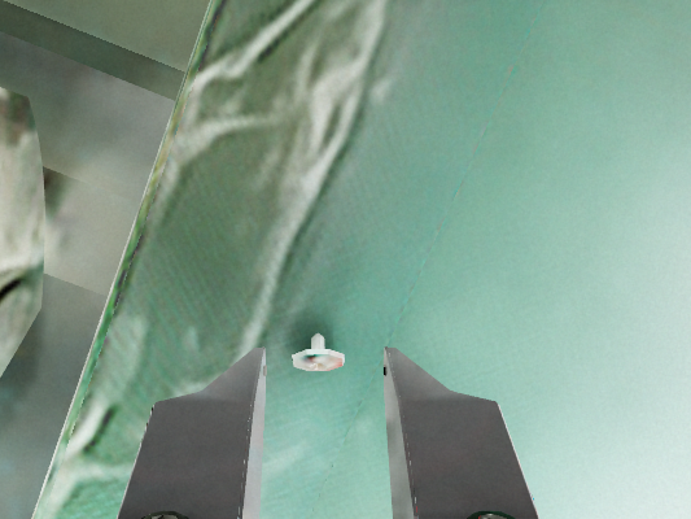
The camera's distance to the spot at (587,245) comes out to 15.9 centimetres.
In camera coordinates, the screw at (323,357) has a depth of 15.7 centimetres.
When the spot at (257,53) and the spot at (200,472) are compared by camera distance, the farther is the spot at (257,53).
The range from the camera to the spot at (179,109) is 15.1 centimetres.
The nearer to the camera, of the spot at (481,271) and the spot at (35,483), is the spot at (481,271).
From the look of it, the spot at (647,241) is 15.9 centimetres from the camera.
The estimated distance from the screw at (323,357) to the spot at (481,271) is 3.0 centimetres.
The spot at (257,53) and the spot at (35,483) are 42.1 centimetres apart.
